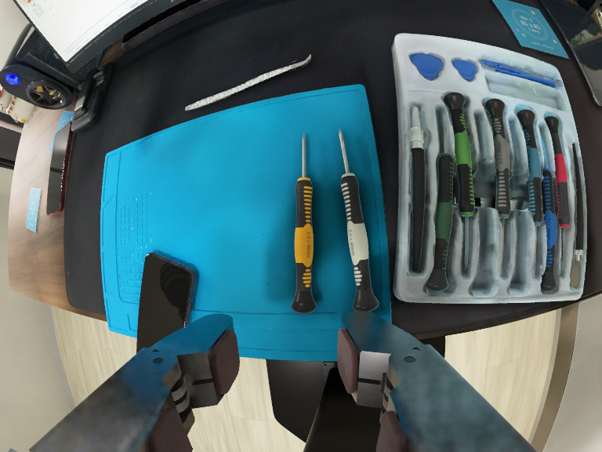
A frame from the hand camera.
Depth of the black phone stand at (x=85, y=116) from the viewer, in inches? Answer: 11.1 inches from the camera.
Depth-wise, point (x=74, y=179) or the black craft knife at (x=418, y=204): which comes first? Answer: The black craft knife at (x=418, y=204) is nearer.
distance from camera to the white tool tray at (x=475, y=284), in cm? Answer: I'd say 16.8 centimeters.
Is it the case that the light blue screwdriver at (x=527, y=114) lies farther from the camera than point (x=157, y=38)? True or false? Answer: false
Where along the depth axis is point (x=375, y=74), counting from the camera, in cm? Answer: Somewhere near 19.9 centimeters.
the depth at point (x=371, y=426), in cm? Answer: Close to 36.1 centimeters.
